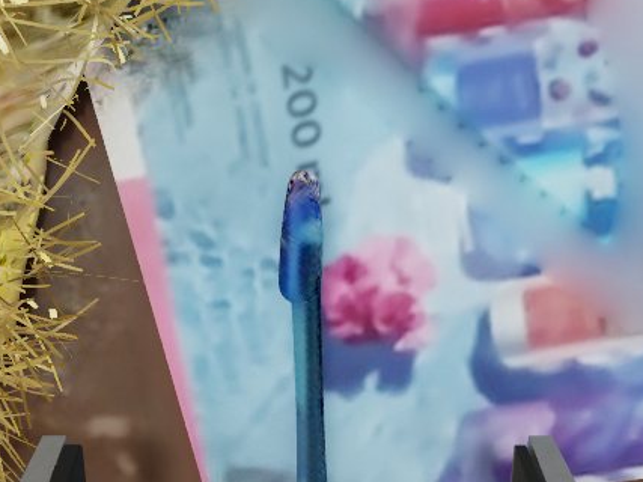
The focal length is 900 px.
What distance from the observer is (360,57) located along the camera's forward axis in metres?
0.211

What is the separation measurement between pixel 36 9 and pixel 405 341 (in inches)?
4.59

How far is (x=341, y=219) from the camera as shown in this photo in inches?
8.62

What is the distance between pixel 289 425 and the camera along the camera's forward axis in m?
0.229

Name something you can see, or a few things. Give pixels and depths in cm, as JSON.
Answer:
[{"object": "blue pen", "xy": [294, 258], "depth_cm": 21.6}]

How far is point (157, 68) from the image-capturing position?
21.0 cm

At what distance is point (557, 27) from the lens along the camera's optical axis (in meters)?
0.212

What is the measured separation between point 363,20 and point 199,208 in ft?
0.196

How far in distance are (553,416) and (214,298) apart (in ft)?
0.297

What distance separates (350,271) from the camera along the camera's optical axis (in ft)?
0.728

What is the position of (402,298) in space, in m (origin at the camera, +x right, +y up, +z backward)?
(0.020, -0.014, -0.224)

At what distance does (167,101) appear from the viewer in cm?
21.2

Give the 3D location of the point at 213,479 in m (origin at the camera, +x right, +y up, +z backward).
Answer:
(-0.028, -0.061, -0.232)

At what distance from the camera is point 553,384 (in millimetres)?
230

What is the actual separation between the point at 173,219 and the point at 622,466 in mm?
130
